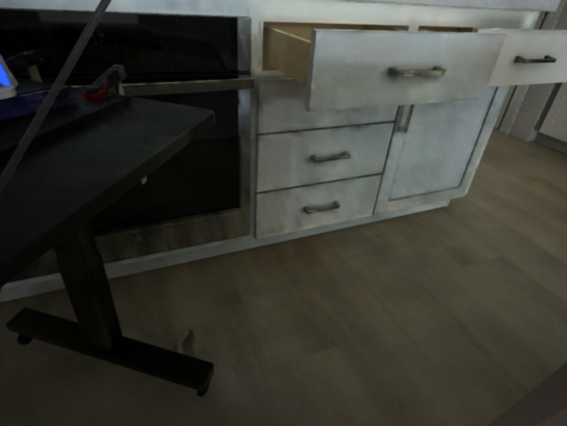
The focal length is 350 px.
the drawer at (276, 203) observed depth: 1.257 m
the point at (503, 243) vs the point at (223, 223) nearer: the point at (223, 223)
deeper object, the point at (361, 347) vs the point at (143, 261): the point at (143, 261)
the point at (137, 206) depth value: 1.042 m
camera-to-point at (283, 168) distance: 1.189 m
viewer distance to the point at (263, 174): 1.170 m
d(the drawer at (276, 203), the point at (137, 206)): 0.466 m
